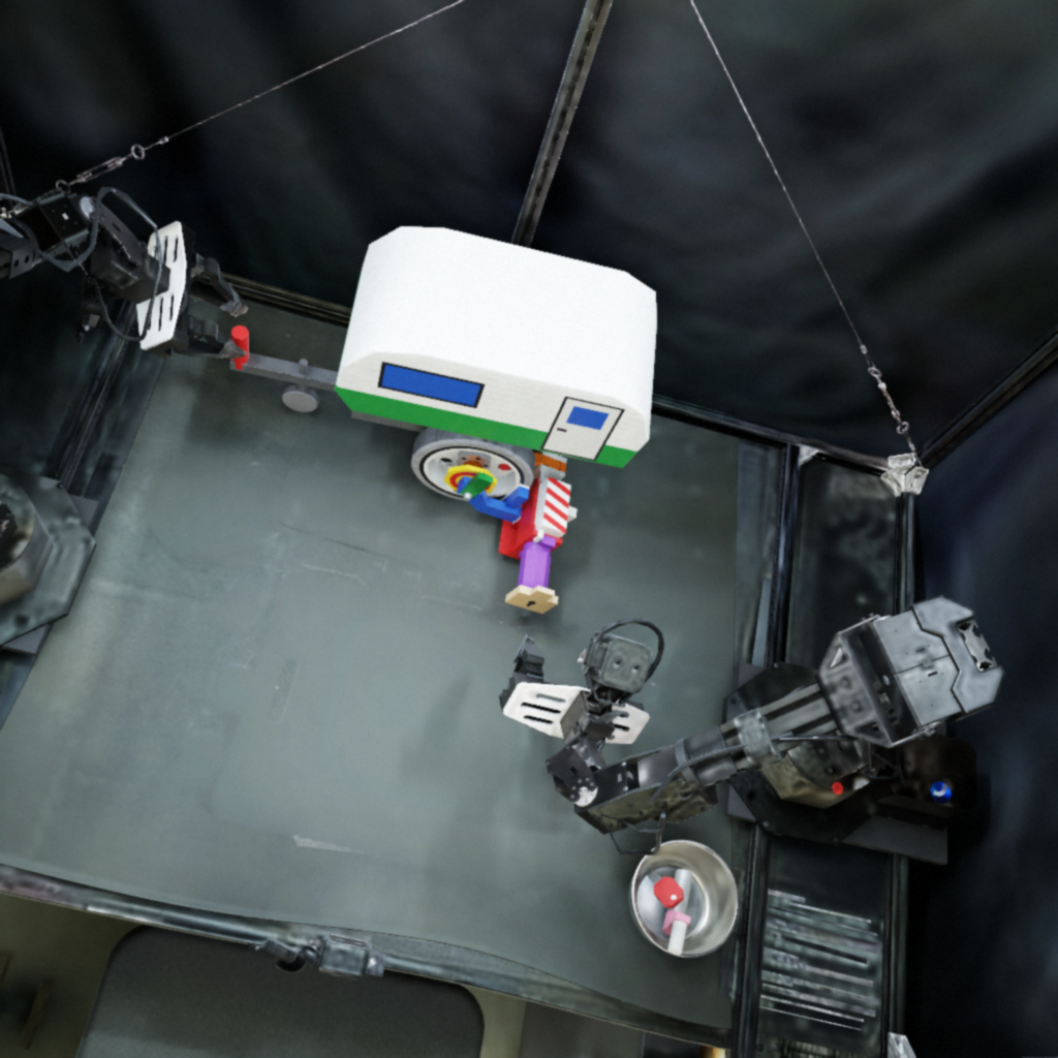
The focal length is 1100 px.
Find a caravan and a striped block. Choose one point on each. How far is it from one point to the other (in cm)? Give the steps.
Caravan: at (577, 361), depth ≈ 112.1 cm
Striped block: at (557, 505), depth ≈ 127.6 cm
Difference in the image plane ≈ 14.5 cm
Depth difference = 127.6 − 112.1 = 15.5 cm
Distance = √(difference in the image plane² + depth difference²) = √(14.5² + 15.5²) = 21.2 cm
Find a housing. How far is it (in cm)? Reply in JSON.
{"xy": [535, 567], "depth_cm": 126.0}
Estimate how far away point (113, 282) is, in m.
1.087
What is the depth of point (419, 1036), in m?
1.240
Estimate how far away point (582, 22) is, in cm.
96.3
